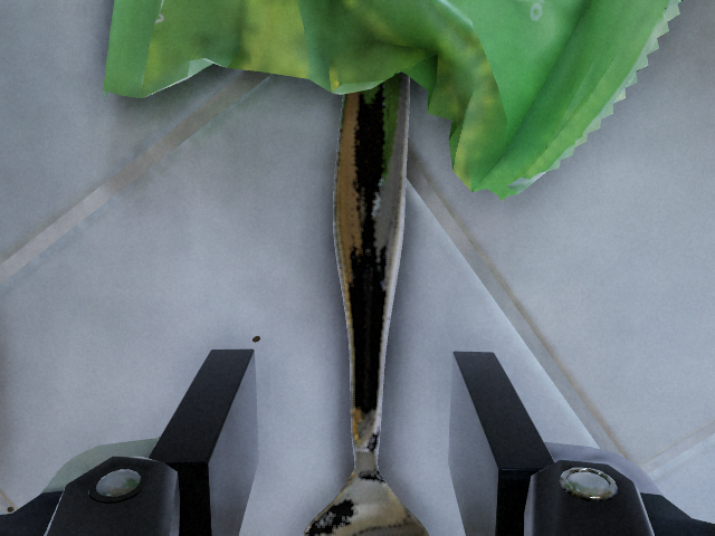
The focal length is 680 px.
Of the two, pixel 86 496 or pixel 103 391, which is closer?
pixel 86 496

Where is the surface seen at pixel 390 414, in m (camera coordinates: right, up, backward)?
(0.007, -0.030, -0.140)

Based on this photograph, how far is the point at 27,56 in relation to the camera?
4.82 inches

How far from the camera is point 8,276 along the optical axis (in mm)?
134

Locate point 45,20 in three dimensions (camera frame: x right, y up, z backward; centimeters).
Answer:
(-5.5, 4.4, -12.1)

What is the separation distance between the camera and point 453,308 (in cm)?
13.5

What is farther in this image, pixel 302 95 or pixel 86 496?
pixel 302 95

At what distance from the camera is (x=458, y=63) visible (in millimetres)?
91

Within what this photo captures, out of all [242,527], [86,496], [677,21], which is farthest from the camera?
[242,527]

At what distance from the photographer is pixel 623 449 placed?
14.3 cm

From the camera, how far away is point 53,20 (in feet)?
0.397

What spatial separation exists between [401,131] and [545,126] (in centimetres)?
3.9

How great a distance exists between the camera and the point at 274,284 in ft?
0.437

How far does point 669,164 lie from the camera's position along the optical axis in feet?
0.418

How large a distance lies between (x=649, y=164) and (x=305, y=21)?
0.235ft

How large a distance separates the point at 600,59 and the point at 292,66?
43mm

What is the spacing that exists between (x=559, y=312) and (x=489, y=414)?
52mm
